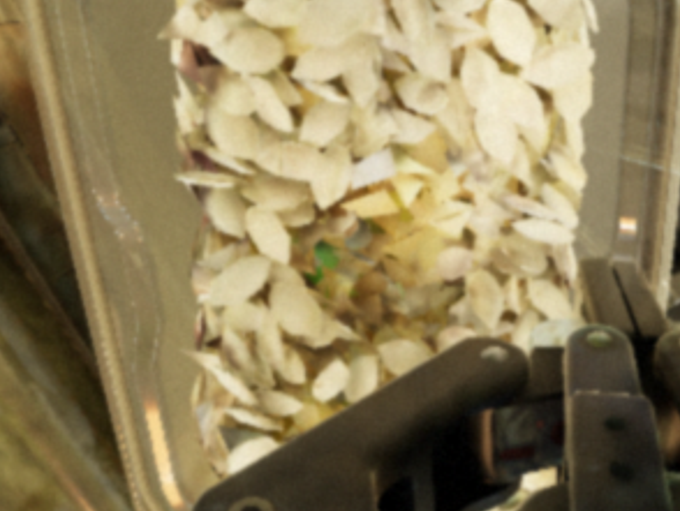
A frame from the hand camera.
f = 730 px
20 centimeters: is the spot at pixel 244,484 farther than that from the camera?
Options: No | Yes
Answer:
No
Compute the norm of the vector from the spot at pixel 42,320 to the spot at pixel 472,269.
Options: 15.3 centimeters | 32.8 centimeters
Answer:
15.3 centimeters
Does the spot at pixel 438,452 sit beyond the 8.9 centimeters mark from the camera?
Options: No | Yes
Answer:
Yes
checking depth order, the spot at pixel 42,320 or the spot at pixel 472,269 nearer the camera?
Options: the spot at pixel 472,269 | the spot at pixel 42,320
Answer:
the spot at pixel 472,269
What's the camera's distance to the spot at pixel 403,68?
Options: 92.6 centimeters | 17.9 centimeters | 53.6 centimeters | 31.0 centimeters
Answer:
17.9 centimeters
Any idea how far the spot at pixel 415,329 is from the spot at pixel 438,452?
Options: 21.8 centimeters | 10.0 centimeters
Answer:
10.0 centimeters
